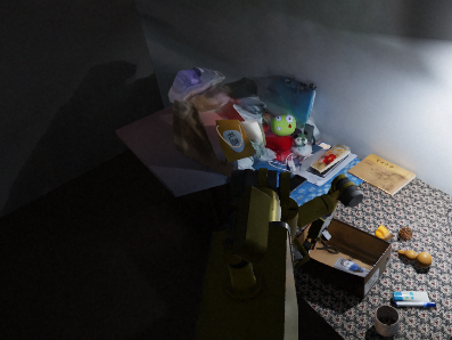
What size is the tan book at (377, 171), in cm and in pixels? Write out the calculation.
Actual size ~ 25.0 cm
Edges: (358, 162), (405, 185)
Size in the image = sqrt((405 - 358)**2 + (185 - 162)**2) = 52 px
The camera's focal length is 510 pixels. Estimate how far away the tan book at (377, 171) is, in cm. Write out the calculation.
Distance from the camera = focal length * actual size / size in the image = 510 * 25.0 / 52 = 245.2 cm
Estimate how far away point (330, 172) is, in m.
2.38
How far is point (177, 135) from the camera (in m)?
2.55
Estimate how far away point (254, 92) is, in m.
2.76
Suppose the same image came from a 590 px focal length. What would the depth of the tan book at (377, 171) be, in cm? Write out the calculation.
Distance from the camera = focal length * actual size / size in the image = 590 * 25.0 / 52 = 283.7 cm
